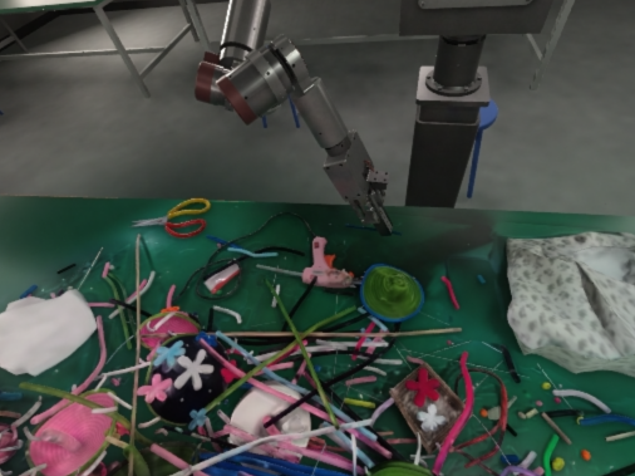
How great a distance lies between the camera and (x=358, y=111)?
2.25 m

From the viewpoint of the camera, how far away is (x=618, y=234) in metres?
0.62

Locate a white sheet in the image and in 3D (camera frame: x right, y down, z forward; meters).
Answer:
[48, 338], at (-0.526, 0.194, 0.650)

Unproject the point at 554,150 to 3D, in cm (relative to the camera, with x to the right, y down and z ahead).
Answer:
(133.5, -49.9, 180.1)

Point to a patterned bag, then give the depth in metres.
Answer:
[556,310], 0.516 metres

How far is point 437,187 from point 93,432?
971mm

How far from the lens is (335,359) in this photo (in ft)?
1.81

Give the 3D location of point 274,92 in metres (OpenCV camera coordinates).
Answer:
(-0.055, -0.183, 0.399)

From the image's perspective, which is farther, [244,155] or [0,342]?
[244,155]

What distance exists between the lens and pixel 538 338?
0.51m

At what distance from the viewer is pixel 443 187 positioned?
1.00 meters

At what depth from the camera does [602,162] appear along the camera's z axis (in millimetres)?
1704

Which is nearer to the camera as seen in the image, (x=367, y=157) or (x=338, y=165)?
(x=338, y=165)

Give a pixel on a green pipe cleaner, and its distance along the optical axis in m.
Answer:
(70, 397), 0.459 m

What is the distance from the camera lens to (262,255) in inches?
27.73

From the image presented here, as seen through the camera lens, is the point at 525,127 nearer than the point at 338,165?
No

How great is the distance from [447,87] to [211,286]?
0.72m

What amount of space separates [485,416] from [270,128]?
212.6 cm

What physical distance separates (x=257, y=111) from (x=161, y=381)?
40.7 cm

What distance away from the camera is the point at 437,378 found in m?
0.50
